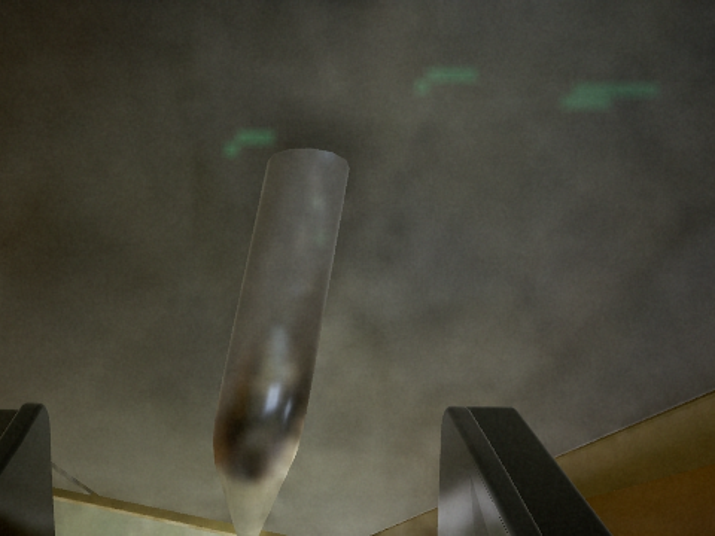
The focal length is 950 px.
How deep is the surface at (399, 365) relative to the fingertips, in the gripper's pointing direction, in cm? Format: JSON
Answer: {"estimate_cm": 8.5}
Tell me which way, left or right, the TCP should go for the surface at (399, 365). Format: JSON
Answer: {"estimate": "right"}
